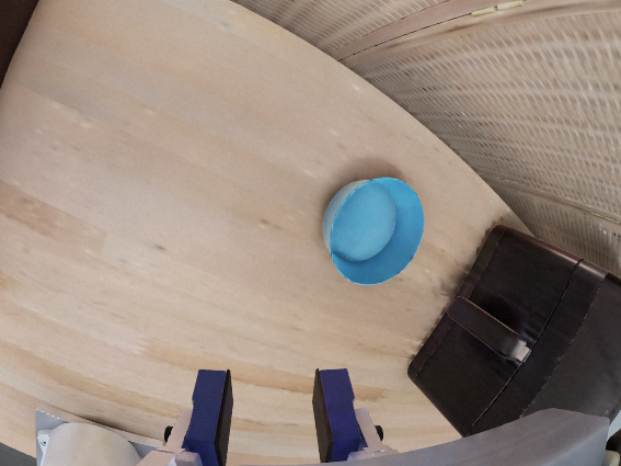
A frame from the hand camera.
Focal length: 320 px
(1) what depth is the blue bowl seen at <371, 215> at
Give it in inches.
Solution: The z-distance from the camera to the blue bowl seen at <371, 215> is 14.4 inches.
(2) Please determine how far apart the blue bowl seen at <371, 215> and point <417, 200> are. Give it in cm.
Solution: The vector from the blue bowl seen at <371, 215> to point <417, 200> has a length of 5.8 centimetres.
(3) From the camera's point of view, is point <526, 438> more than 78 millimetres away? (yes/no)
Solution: no
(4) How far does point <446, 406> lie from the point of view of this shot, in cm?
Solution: Relative to the camera, point <446, 406> sits at a depth of 38.8 centimetres.
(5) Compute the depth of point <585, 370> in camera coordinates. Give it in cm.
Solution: Measured from the camera, point <585, 370> is 25.4 centimetres away.
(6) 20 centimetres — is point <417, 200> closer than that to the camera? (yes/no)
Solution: no
